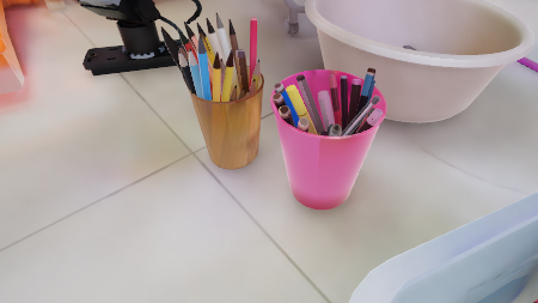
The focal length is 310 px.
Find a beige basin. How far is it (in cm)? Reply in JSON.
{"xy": [464, 56], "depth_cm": 37.6}
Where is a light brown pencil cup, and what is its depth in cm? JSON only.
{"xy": [219, 120], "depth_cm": 34.0}
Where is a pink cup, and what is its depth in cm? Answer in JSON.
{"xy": [305, 157], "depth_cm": 29.4}
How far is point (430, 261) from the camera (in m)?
0.138
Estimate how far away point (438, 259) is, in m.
0.139
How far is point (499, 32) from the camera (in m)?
0.545
